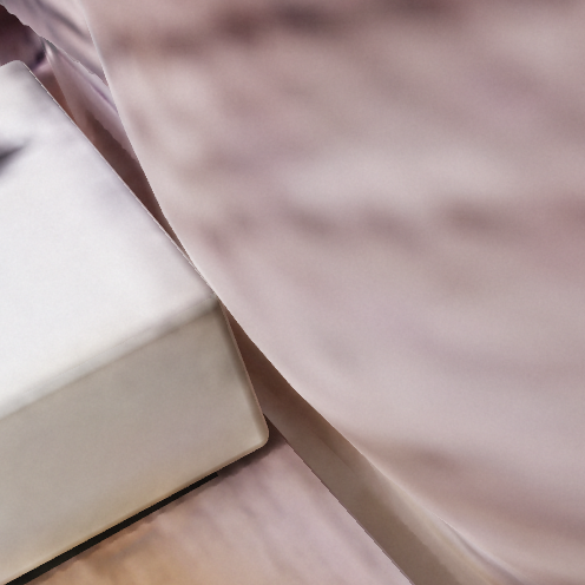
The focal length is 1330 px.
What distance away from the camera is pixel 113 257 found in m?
0.28

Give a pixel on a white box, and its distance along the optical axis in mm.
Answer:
(80, 347), 258 mm

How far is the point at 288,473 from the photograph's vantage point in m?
0.28

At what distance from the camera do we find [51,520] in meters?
0.27

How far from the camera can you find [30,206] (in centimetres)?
30.5
